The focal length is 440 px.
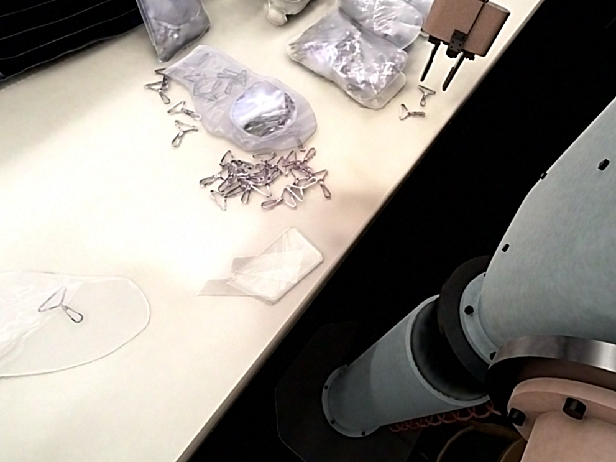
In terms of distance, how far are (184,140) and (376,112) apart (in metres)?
0.422

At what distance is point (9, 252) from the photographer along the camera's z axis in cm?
73.6

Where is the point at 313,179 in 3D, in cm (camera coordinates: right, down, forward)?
(1.3, -10.4, 86.7)

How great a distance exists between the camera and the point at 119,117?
877 millimetres

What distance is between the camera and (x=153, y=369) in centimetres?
68.5

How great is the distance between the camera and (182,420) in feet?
2.165

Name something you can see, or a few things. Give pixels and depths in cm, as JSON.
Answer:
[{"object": "clear plastic bag", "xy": [286, 268], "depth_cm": 77.2}, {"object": "filled clear bag", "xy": [371, 86], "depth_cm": 94.2}]

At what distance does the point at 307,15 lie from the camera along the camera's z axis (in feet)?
3.574

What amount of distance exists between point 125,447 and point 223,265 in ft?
0.954

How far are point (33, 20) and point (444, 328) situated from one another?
0.883m

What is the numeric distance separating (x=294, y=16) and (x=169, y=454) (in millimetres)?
974

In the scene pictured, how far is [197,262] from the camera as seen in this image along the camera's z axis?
0.767 meters

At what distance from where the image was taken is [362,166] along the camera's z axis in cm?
90.1

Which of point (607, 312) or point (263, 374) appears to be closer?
point (607, 312)

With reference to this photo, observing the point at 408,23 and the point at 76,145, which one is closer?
the point at 76,145

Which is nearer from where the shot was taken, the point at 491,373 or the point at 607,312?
the point at 607,312

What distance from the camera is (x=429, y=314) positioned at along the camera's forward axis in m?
0.641

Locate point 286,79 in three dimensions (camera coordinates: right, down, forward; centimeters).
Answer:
(-4.6, -34.7, 98.2)
